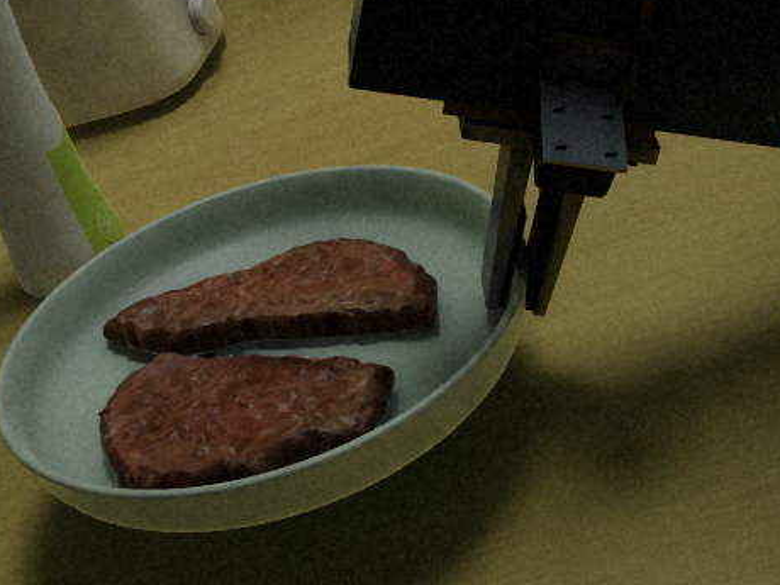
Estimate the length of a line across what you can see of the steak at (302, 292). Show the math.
Real size ≈ 13.7 cm
Opposite edges: (118, 313), (434, 278)
Size in pixels = √((434 − 118)² + (313 − 278)²) = 318 px
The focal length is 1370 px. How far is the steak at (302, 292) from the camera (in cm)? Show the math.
Distance = focal length × real size ÷ size in pixels = 1370 × 13.7 ÷ 318 = 59.0 cm
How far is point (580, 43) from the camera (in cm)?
44.7
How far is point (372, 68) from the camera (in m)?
0.458
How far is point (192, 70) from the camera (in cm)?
92.7
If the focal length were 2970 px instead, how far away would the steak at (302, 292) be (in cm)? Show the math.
Distance = focal length × real size ÷ size in pixels = 2970 × 13.7 ÷ 318 = 128.0 cm
